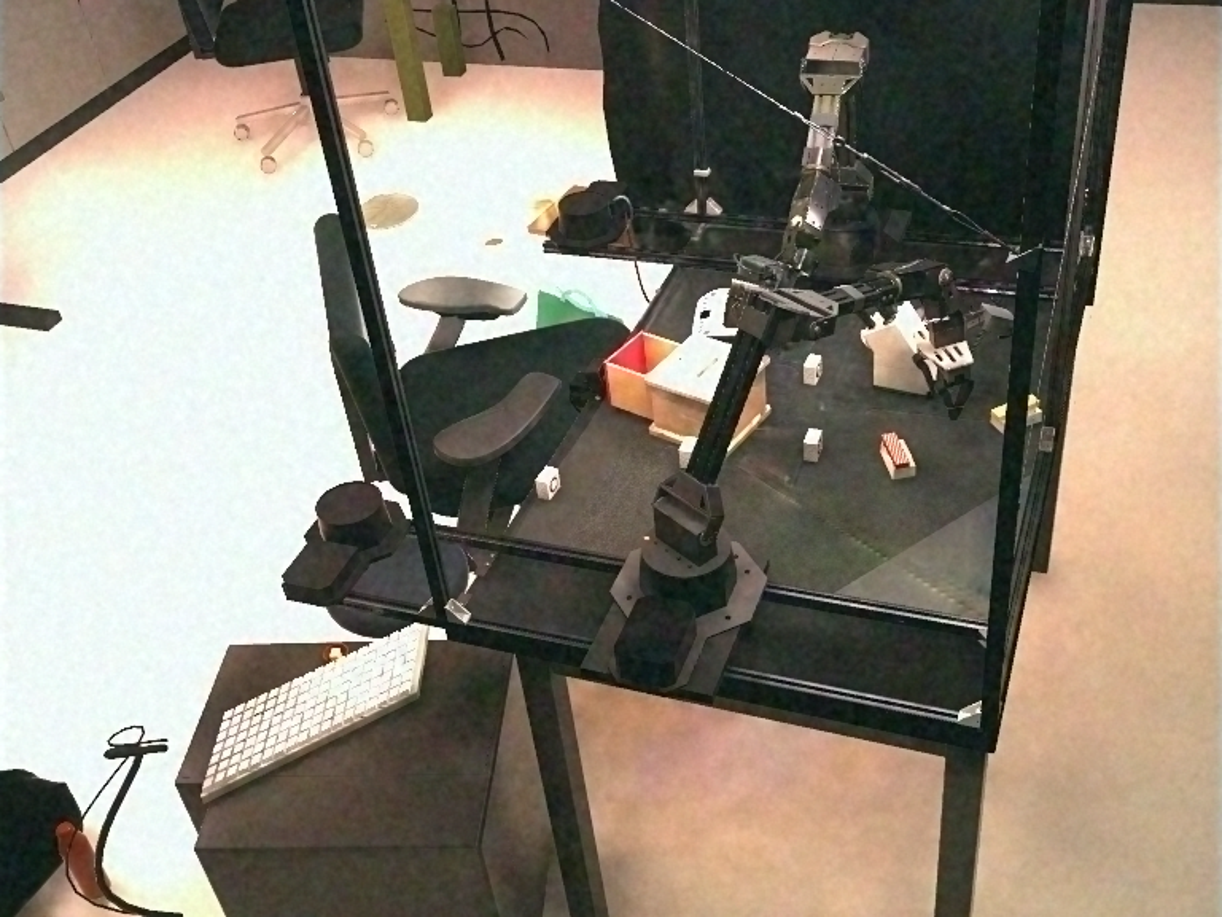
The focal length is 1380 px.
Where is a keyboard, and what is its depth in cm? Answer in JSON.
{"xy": [299, 720], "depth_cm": 215.7}
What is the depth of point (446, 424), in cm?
271.7
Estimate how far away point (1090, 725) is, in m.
2.655
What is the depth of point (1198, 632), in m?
2.810
